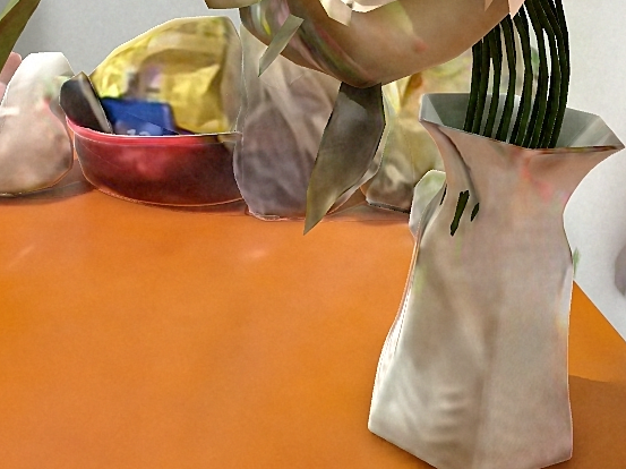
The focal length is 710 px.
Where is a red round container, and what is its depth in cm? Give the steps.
Position in the image: (182, 173)
Edges: (78, 157), (233, 171)
Apparent size = √((233 − 78)² + (171 − 157)²) = 156 px
Real size ≈ 13.2 cm
Distance = focal length × real size ÷ apparent size = 710 × 13.2 ÷ 156 = 60.1 cm
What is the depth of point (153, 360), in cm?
39.4
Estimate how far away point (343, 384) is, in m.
0.39
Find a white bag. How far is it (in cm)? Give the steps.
Position in the image: (10, 152)
Edges: (11, 194), (67, 61)
Apparent size = √((67 − 11)² + (194 − 61)²) = 144 px
Real size ≈ 12.3 cm
Distance = focal length × real size ÷ apparent size = 710 × 12.3 ÷ 144 = 60.6 cm
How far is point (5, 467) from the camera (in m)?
0.31
